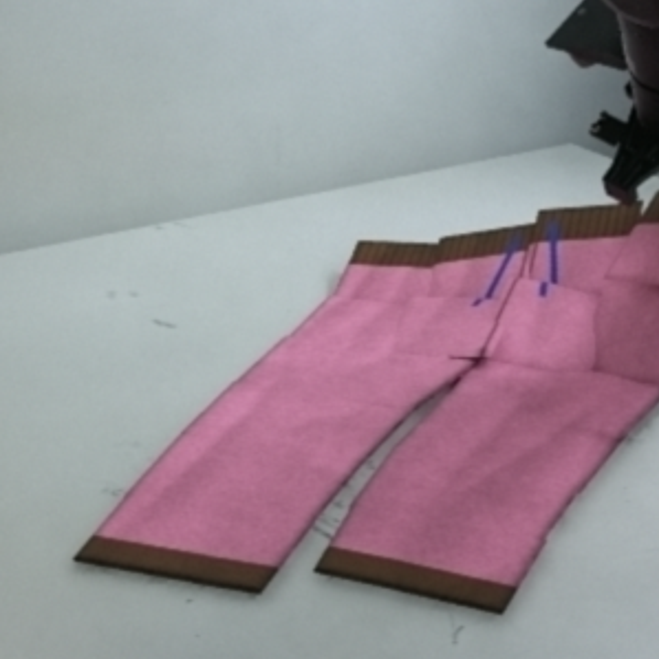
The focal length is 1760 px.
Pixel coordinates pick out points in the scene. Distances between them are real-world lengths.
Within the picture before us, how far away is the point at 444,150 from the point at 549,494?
634mm

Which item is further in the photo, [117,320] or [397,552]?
[117,320]

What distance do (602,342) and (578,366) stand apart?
0.027m

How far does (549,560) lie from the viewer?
0.959m

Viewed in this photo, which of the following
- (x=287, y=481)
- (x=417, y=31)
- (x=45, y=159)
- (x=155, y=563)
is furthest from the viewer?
(x=417, y=31)

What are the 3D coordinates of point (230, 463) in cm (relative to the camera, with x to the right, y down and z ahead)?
(-5.9, 8.0, 104.5)

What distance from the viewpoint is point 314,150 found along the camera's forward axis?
1.518 meters

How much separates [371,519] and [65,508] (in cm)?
17.5

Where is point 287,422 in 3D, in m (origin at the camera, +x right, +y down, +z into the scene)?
(-0.026, 0.058, 1.098)

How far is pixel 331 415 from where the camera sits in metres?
1.108

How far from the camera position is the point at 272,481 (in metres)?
1.026

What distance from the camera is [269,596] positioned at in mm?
921

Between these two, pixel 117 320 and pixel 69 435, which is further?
pixel 117 320

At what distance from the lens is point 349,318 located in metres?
1.250

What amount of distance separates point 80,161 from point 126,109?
0.185ft

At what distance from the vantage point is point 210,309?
127.7cm

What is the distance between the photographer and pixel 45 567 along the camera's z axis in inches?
37.12

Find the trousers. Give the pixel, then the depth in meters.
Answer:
[468,499], 1.010 meters
